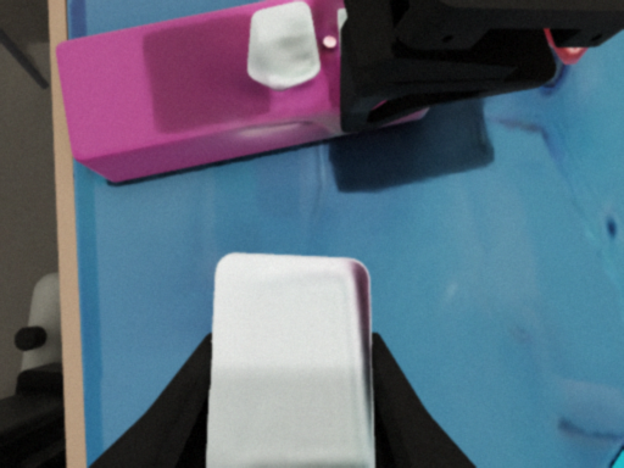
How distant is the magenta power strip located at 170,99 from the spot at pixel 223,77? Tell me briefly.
2.3 centimeters or so.
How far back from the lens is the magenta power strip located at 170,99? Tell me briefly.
Maybe 16.3 centimeters.
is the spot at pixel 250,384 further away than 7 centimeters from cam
yes
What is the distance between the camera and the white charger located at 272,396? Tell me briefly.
Somewhere near 10.5 centimeters.
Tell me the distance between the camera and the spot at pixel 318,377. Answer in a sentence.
I'd say 10.5 centimeters.
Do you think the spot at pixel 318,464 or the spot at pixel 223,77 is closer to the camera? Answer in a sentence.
The nearer one is the spot at pixel 318,464.
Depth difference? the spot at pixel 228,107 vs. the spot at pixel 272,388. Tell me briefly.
Close to 5.7 centimeters.
